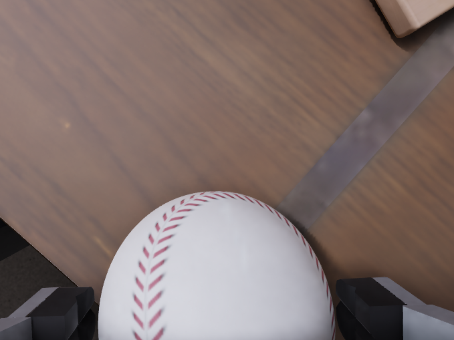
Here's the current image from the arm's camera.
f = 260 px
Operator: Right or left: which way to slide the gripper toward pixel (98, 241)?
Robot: left
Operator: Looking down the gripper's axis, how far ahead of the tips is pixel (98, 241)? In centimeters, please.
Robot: 4.0 cm
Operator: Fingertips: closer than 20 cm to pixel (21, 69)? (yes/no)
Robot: yes
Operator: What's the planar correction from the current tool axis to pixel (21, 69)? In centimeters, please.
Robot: left 9.0 cm, then up 8.7 cm
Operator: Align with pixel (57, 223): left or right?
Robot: left
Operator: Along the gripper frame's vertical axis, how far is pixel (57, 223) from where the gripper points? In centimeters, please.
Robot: up 1.4 cm
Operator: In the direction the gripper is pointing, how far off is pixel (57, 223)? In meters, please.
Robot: 0.040 m
